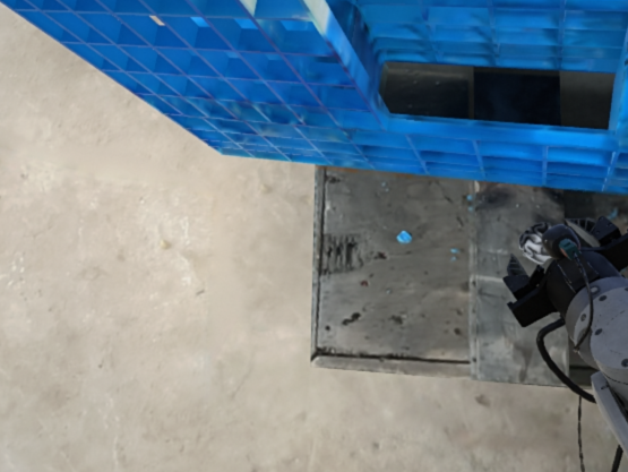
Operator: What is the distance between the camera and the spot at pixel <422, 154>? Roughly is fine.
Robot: Estimated at 82 cm.
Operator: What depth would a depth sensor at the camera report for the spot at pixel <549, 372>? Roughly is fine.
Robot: I'd estimate 81 cm.
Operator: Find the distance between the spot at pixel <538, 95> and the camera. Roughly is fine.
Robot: Roughly 87 cm.
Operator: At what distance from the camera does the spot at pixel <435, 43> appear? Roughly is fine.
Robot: 81 cm from the camera.
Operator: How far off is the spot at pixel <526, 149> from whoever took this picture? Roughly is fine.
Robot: The spot at pixel <526, 149> sits about 75 cm away.
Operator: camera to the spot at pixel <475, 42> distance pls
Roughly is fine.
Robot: 82 cm.
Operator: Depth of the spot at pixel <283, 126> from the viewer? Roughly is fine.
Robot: The camera is 83 cm from the spot at pixel <283, 126>.
